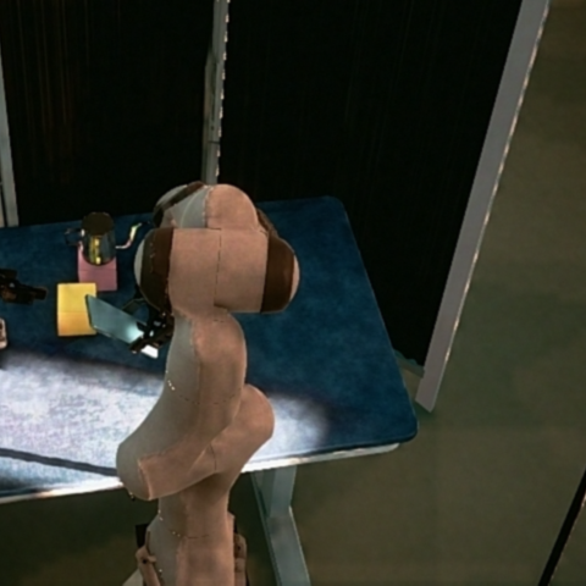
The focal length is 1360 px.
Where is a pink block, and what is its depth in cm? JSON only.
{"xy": [105, 276], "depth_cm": 263.8}
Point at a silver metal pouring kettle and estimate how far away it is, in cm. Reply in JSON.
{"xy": [92, 226], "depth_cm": 258.1}
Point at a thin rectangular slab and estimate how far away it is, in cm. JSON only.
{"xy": [100, 320], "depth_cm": 235.4}
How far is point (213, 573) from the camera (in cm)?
217.0
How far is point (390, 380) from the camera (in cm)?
255.4
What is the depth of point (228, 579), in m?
2.18
